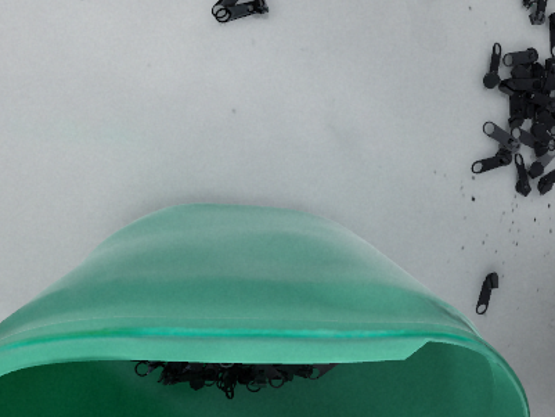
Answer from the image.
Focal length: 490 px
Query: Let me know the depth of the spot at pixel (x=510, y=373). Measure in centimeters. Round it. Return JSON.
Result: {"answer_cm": 12}
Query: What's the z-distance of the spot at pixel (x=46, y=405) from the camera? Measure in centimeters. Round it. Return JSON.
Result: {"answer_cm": 19}
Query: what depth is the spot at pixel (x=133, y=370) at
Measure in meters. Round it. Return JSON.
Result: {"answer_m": 0.28}
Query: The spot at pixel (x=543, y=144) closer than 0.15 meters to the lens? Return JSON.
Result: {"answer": false}
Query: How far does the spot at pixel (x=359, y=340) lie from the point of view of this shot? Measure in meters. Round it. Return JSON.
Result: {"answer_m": 0.11}
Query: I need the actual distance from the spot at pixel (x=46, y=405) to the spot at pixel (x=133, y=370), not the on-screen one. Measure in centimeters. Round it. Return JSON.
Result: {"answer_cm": 10}
